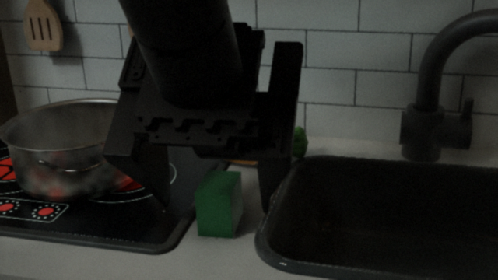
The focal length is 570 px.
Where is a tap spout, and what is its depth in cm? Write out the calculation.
Location: (454, 31)
Edges: (415, 100), (486, 9)
Size in the image = √((486 - 415)² + (100 - 9)²) = 115 px
Real size ≈ 9.6 cm
Depth = focal length · real size / size in the image = 570 · 9.6 / 115 = 47.6 cm
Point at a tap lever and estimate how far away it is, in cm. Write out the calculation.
Location: (461, 143)
Edges: (463, 150), (468, 97)
Size in the image = √((468 - 463)² + (150 - 97)²) = 53 px
Real size ≈ 4.8 cm
Depth = focal length · real size / size in the image = 570 · 4.8 / 53 = 51.6 cm
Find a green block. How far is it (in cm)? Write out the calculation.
Location: (215, 186)
Edges: (218, 170), (218, 237)
Size in the image = 237 - 170 = 67 px
Real size ≈ 5.2 cm
Depth = focal length · real size / size in the image = 570 · 5.2 / 67 = 44.2 cm
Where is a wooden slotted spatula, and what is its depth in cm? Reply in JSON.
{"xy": [37, 31], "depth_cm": 59.8}
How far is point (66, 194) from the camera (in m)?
0.464
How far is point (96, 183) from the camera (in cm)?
46.8
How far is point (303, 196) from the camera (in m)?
0.521
